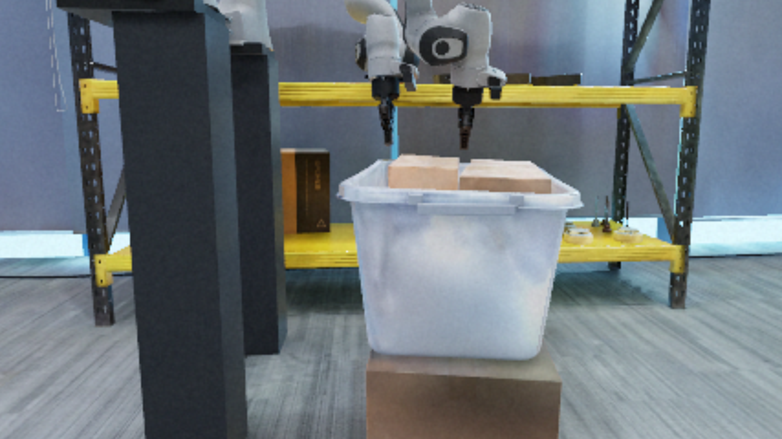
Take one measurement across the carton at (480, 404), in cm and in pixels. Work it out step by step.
Physical span ≈ 36.1 cm
Edge pixels: (366, 404), (559, 404)
Apparent span = 559 - 366 = 193 px
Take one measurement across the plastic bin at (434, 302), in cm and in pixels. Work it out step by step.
Physical span ≈ 37.2 cm
Edge pixels: (357, 255), (556, 265)
Apparent span = sqrt((556 - 357)^2 + (265 - 255)^2) = 199 px
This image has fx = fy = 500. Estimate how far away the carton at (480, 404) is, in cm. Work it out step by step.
Depth = focal length * physical span / apparent span = 500 * 36.1 / 193 = 93.5 cm
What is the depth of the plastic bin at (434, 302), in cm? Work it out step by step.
Depth = focal length * physical span / apparent span = 500 * 37.2 / 199 = 93.5 cm
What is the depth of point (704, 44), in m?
1.637
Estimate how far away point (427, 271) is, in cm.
94.6
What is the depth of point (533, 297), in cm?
94.3
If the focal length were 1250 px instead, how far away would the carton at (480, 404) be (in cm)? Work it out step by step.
Depth = focal length * physical span / apparent span = 1250 * 36.1 / 193 = 233.8 cm
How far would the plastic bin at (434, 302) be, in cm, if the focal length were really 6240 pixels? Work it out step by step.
Depth = focal length * physical span / apparent span = 6240 * 37.2 / 199 = 1166.5 cm
